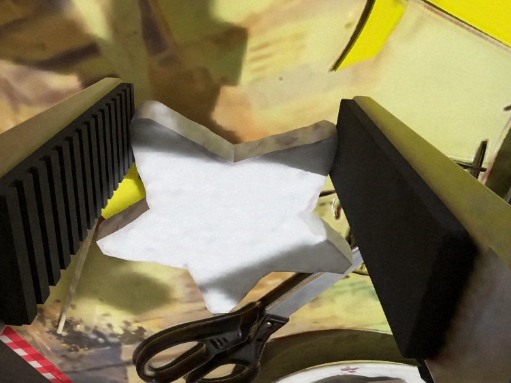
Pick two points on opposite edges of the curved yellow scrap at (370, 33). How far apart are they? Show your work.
True size ~ 1.1 cm
Edge pixels: (361, 28), (386, 42)
Size in pixels = sqrt((386 - 361)**2 + (42 - 28)**2) = 29 px
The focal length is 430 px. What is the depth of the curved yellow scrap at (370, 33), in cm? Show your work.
Distance from the camera = focal length * true size / size in pixels = 430 * 1.1 / 29 = 16.3 cm
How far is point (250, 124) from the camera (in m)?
0.179
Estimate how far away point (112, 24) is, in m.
0.155
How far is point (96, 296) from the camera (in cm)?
26.2
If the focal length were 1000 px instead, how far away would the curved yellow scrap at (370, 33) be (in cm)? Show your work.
Distance from the camera = focal length * true size / size in pixels = 1000 * 1.1 / 29 = 37.9 cm
